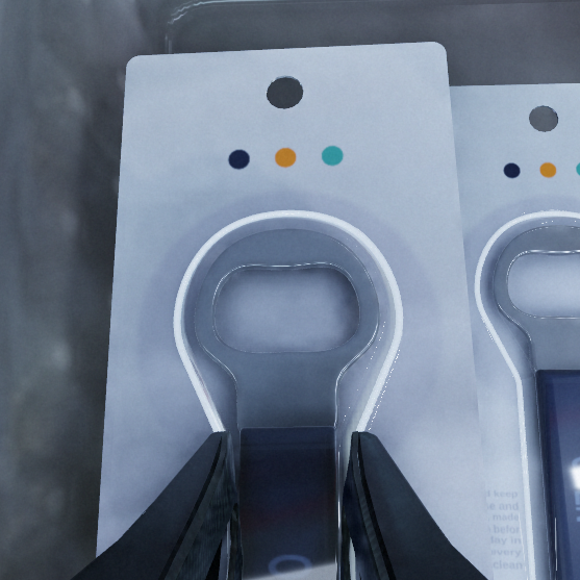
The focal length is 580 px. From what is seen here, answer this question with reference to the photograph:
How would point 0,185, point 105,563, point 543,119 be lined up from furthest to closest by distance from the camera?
point 543,119 → point 0,185 → point 105,563

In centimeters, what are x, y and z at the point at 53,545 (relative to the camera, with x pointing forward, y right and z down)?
(11.8, -4.8, 5.2)

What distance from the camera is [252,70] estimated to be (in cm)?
12.9

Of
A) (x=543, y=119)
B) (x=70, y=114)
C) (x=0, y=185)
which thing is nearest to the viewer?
(x=0, y=185)

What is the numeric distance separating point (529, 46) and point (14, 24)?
13.9 centimetres

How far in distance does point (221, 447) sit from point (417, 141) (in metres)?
0.07

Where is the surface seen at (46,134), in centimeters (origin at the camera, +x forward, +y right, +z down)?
(12.8, -5.4, -3.4)

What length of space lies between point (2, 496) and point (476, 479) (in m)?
0.09

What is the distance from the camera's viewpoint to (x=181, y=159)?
125mm

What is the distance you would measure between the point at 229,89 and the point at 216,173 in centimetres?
2.0

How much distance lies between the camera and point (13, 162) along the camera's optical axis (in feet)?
0.38

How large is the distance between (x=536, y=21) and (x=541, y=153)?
43 millimetres

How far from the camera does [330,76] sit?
128mm

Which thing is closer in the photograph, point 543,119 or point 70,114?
point 70,114

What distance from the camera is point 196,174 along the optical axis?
0.12m

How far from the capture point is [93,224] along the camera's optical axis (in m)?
0.14

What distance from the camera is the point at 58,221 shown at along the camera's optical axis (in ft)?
0.41

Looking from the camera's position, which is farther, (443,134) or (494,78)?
(494,78)

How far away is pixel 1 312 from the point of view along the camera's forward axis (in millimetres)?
111

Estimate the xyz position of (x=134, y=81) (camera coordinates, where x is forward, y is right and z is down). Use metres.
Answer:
(0.130, -0.035, -0.047)

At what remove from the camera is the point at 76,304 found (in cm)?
13.1

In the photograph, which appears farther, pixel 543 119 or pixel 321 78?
pixel 543 119

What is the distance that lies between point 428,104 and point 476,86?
54 millimetres
